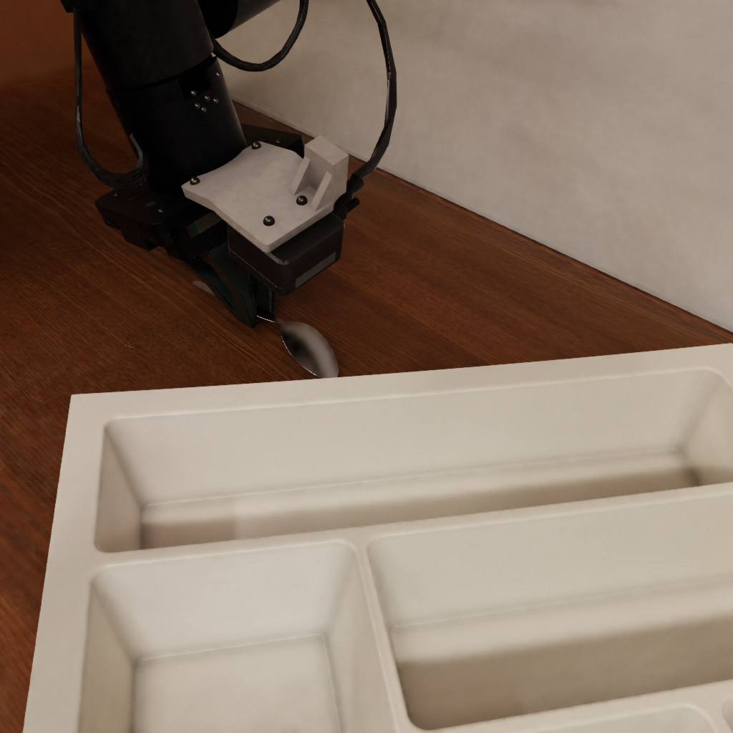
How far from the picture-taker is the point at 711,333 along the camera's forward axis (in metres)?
0.500

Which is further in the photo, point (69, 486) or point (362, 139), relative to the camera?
point (362, 139)

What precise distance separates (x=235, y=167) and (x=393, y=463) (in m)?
0.167

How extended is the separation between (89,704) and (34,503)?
14.0 cm

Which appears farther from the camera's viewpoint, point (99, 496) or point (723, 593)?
point (723, 593)

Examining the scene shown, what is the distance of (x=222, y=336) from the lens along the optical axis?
467mm

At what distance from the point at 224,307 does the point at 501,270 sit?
0.641 ft

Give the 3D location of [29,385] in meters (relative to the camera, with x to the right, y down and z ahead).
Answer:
(-0.184, 0.010, 0.423)

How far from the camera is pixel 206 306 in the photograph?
0.490 metres

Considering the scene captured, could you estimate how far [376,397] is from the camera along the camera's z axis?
0.360 metres

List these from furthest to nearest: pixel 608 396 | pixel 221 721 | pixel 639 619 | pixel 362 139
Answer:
pixel 362 139 > pixel 608 396 > pixel 639 619 > pixel 221 721

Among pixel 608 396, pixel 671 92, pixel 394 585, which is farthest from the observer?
pixel 671 92

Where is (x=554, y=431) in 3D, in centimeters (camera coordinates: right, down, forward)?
(9.5, 3.3, 39.1)

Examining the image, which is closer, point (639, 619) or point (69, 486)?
point (69, 486)

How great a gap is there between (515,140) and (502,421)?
0.259 m

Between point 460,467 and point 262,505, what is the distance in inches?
3.95

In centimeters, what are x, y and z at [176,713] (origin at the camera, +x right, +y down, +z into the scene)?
(-7.1, 12.9, 28.7)

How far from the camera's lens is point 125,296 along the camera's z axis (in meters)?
0.492

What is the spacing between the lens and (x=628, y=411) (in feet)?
1.294

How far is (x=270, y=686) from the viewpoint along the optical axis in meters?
0.298

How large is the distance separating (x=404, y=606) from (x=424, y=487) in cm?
7.6

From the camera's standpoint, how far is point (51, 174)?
61.4 cm

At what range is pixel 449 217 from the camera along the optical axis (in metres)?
0.599
